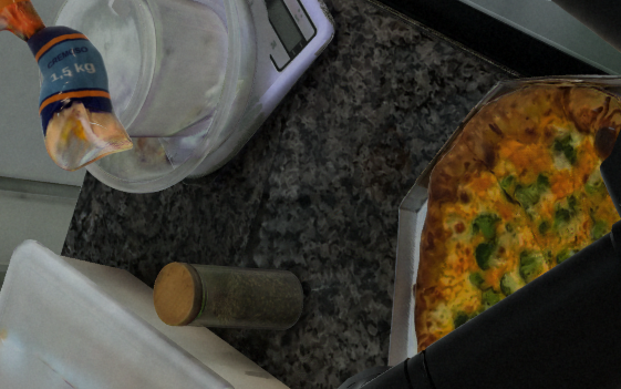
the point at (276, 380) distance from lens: 2.2 metres
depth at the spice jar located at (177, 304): 2.2 metres
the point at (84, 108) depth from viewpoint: 2.2 metres
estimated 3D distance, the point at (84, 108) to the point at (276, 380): 0.3 metres
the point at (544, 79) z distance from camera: 2.0 metres
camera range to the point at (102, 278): 2.3 metres
